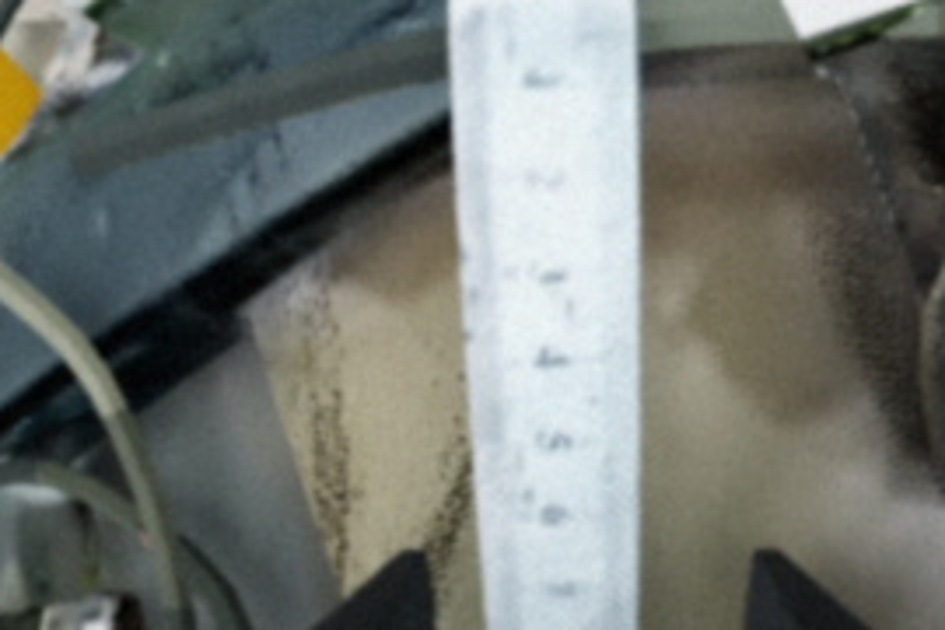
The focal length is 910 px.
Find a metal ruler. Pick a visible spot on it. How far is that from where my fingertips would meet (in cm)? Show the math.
Where the fingertips would meet: at (590, 590), depth ≈ 10.5 cm
Metal ruler: at (523, 355), depth ≈ 9.9 cm
Ahead = object depth - fingertip depth = 9.9 - 10.5 = -0.6 cm
Right of the fingertips ≈ -0.8 cm
Down from the fingertips ≈ -3.0 cm
Straight-line distance = √(ahead² + right² + down²) = √((-0.6)² + (-0.8)² + (-3.0)²) = 3.2 cm
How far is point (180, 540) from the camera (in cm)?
14.7
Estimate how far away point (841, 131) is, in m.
0.13
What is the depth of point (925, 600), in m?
0.10
